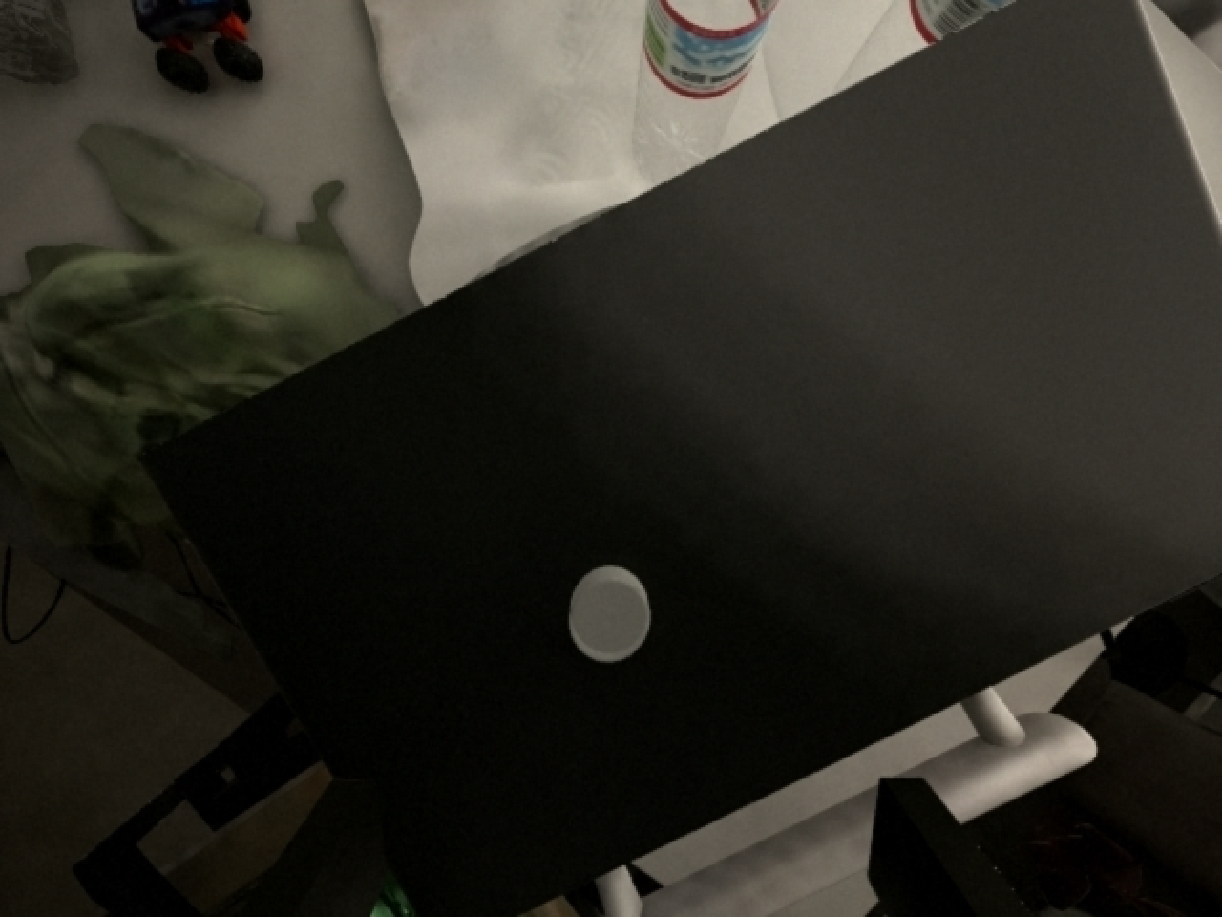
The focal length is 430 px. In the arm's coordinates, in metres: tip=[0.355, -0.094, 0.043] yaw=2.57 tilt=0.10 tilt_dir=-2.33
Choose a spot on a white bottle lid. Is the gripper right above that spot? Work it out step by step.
White bottle lid: at (623, 600)
Where the gripper would land: (618, 642)
Offset right in the picture ≈ 0.002 m
Offset up in the picture ≈ 0.014 m
Picture right, in the arm's axes = (cos(yaw), sin(yaw)) = (cos(2.57), sin(2.57)) = (-0.841, 0.541)
Picture up, in the arm's axes = (-sin(yaw), cos(yaw)) = (-0.541, -0.841)
Move = offset right × picture right + offset up × picture up = 0.002 × (-0.841, 0.541) + 0.014 × (-0.541, -0.841) = (-0.009, -0.011) m
Goal = tip + move = (0.355, -0.094) + (-0.009, -0.011) = (0.346, -0.105) m
Distance to move = √((-0.009)² + (-0.011)²) = 0.014 m
Lined up (within 0.02 m)? 0.014 < 0.02, so yes
